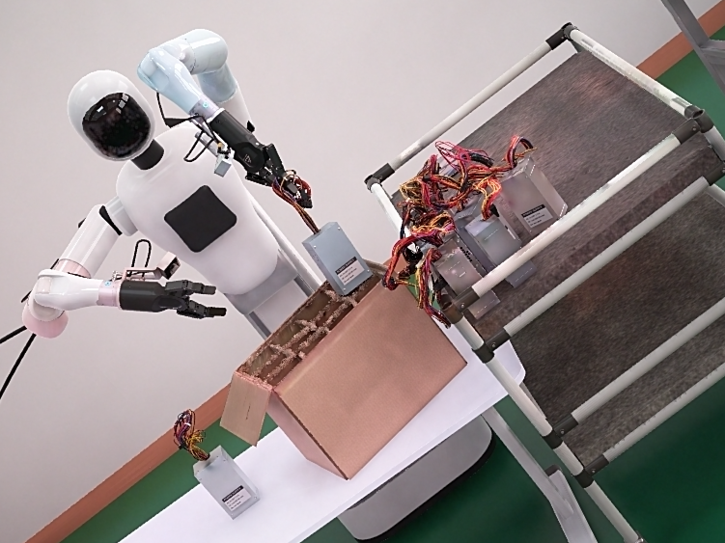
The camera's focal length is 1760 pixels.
I'd like to know which is nearer the camera: the spot at pixel (189, 218) or the grey power supply at (459, 272).
The grey power supply at (459, 272) is the nearer one.
how far away is the grey power supply at (459, 272) from the brown cardboard box at (375, 352)
That's roughly 0.38 m.
How far is the spot at pixel (653, 409) from the spot at pixel (339, 456)?
About 0.71 m apart.
